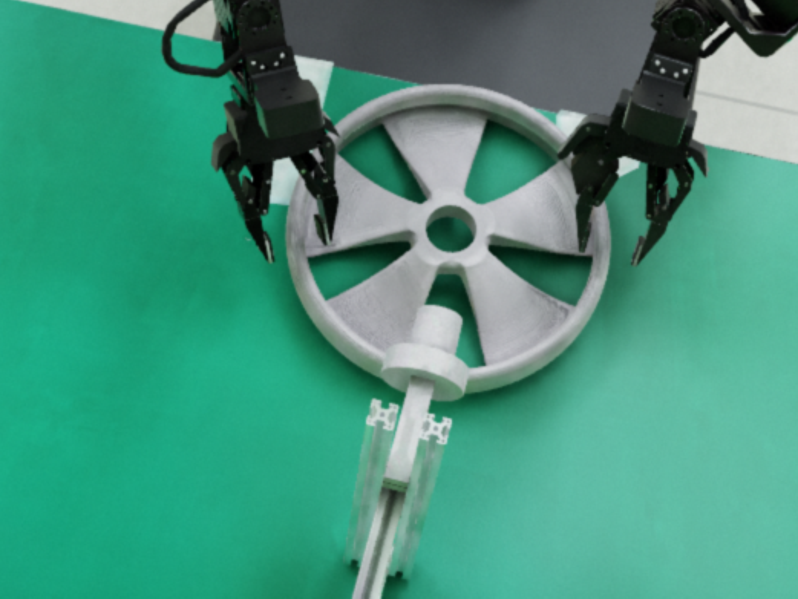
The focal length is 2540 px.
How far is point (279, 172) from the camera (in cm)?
232.9
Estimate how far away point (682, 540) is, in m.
2.25
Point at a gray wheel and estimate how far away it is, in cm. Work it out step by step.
Location: (542, 325)
Opposite edges: (288, 206), (607, 265)
Size in the image = √((607 − 288)² + (265 − 206)²) = 324 px
Actual size ≈ 29.2 cm
Distance from the camera = focal length × actual size ÷ size in the image = 2540 × 29.2 ÷ 324 = 228.9 cm
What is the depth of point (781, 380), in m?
2.32
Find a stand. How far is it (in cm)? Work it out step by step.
Location: (372, 535)
Opposite edges: (363, 442), (439, 464)
Size in the image = √((439 − 363)² + (464 − 442)²) = 79 px
Actual size ≈ 5.9 cm
Distance from the camera = focal length × actual size ÷ size in the image = 2540 × 5.9 ÷ 79 = 189.7 cm
